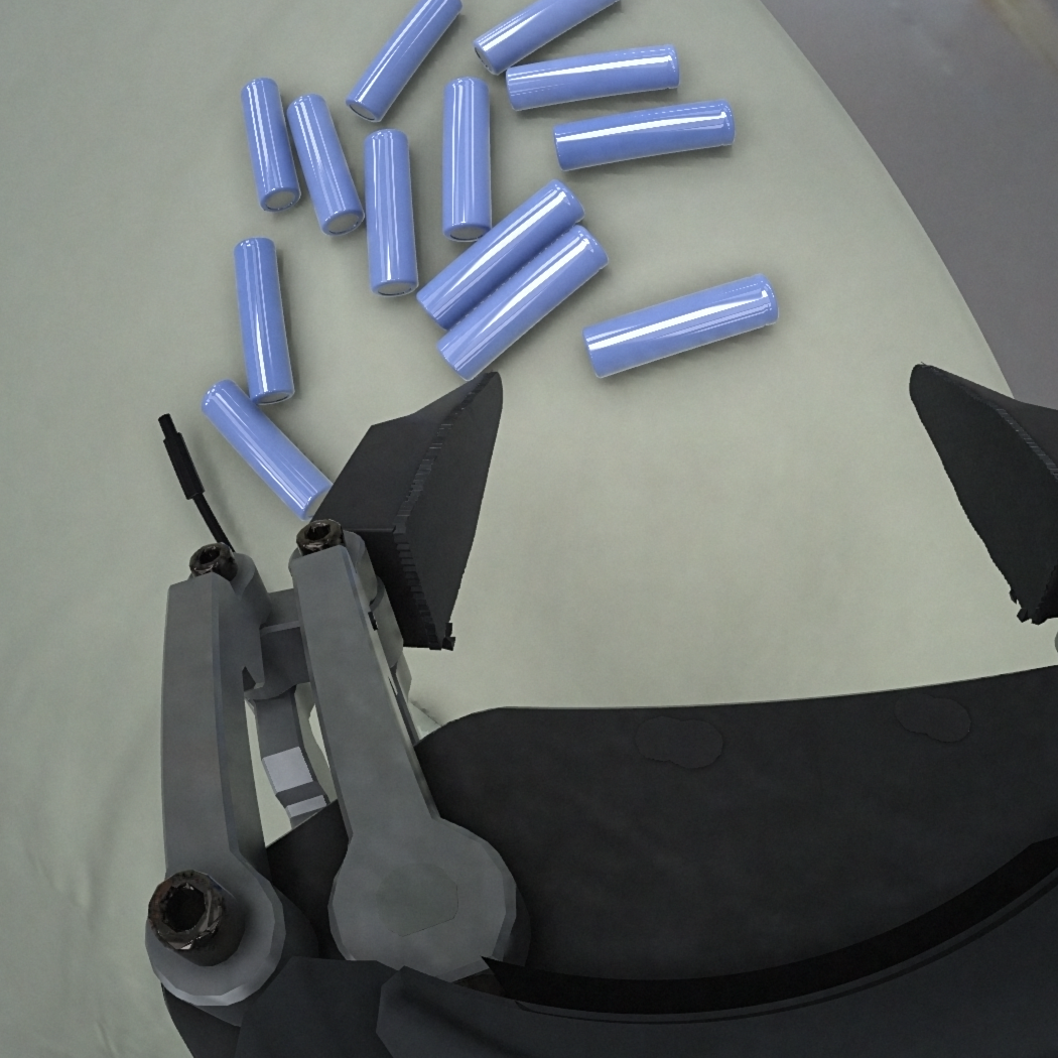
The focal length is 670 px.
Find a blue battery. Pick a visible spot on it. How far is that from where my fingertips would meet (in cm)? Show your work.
Where the fingertips would meet: at (706, 365), depth ≈ 13.3 cm
Blue battery: at (659, 336), depth ≈ 21.4 cm
Forward = object depth - fingertip depth = 21.4 - 13.3 = 8.1 cm
Right of the fingertips ≈ -0.5 cm
Down from the fingertips ≈ -2.1 cm
Total distance = √(forward² + right² + down²) = √(8.1² + (-0.5)² + (-2.1)²) = 8.4 cm
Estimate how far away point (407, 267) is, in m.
0.222
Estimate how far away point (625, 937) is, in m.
0.033
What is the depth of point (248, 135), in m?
0.227
